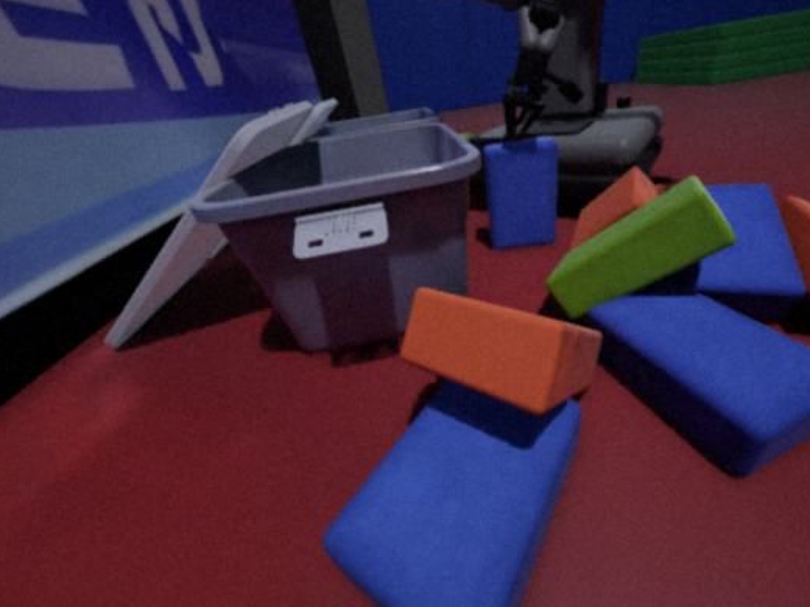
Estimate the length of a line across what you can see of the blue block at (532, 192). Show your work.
Actual size: about 15.0 cm
Edges: (487, 196), (557, 190)
Size in pixels = sqrt((557 - 487)^2 + (196 - 190)^2) = 70 px
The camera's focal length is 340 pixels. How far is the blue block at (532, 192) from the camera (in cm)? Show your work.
Depth = focal length * actual size / size in pixels = 340 * 15.0 / 70 = 72.9 cm
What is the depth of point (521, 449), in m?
0.310
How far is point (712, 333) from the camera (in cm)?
39.5
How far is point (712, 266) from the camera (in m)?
0.496
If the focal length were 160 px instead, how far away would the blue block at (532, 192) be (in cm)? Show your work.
Depth = focal length * actual size / size in pixels = 160 * 15.0 / 70 = 34.3 cm
